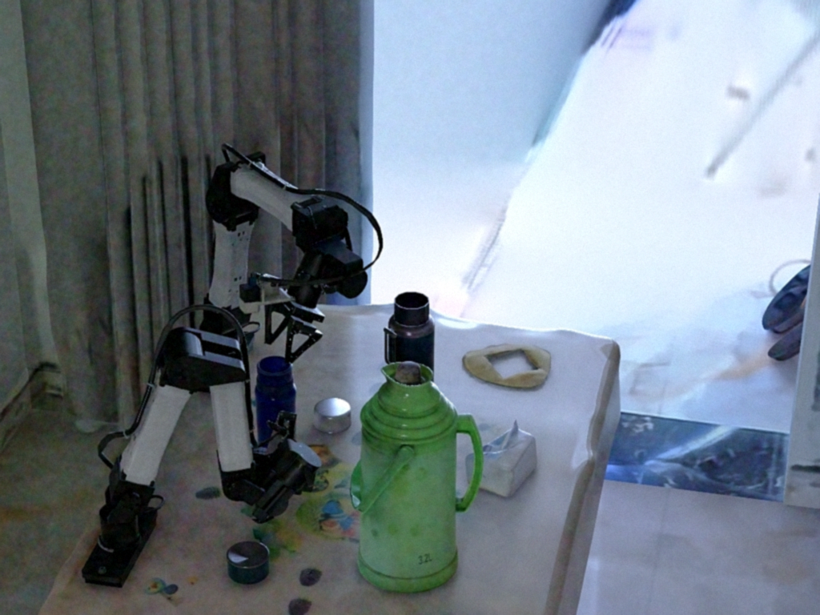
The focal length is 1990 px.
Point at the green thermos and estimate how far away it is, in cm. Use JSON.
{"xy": [423, 469], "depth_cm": 314.7}
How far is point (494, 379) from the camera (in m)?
3.814
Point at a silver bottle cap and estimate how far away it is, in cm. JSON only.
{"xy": [331, 416], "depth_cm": 364.9}
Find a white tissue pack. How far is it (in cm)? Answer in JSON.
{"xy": [516, 457], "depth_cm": 349.0}
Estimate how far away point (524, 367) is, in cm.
386.8
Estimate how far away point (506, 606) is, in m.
3.233
